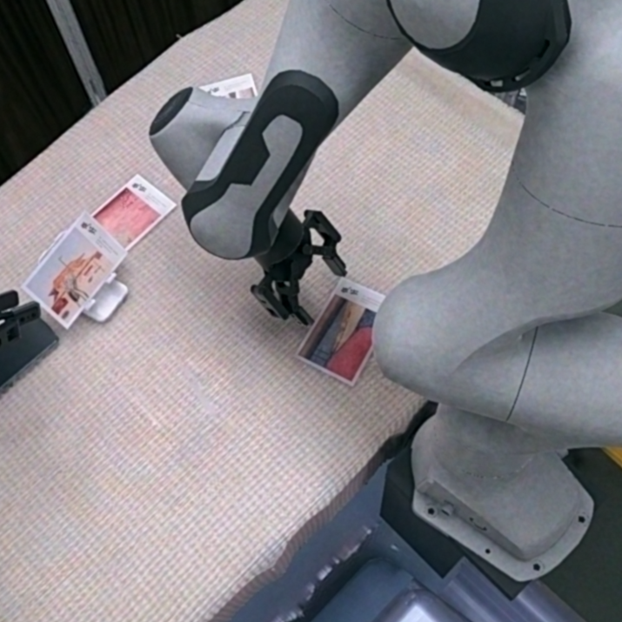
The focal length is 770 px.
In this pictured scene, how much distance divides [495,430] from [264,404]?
379 mm

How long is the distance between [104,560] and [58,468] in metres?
0.140

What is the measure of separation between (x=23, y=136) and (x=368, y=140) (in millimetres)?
1043

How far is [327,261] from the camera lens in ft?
3.391

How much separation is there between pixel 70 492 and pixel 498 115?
0.838m

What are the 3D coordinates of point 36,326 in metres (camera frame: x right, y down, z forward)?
(-0.391, 0.022, 1.080)

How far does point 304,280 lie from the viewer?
1103mm

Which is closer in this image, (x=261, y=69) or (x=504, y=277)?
(x=504, y=277)

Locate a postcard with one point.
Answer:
(90, 252)

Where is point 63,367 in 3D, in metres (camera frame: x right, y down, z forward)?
(-0.347, 0.079, 1.062)

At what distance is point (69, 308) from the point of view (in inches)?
41.32

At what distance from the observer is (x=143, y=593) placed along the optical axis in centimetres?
92.5

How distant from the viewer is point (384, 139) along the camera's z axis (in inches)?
47.38

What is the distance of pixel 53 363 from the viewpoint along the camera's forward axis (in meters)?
1.066

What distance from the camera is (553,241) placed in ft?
1.666

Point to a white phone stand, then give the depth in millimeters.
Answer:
[109, 301], 1093 millimeters

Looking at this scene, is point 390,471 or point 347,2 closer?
point 347,2

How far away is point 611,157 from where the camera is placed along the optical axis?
1.498 feet

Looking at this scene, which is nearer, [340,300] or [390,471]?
[390,471]
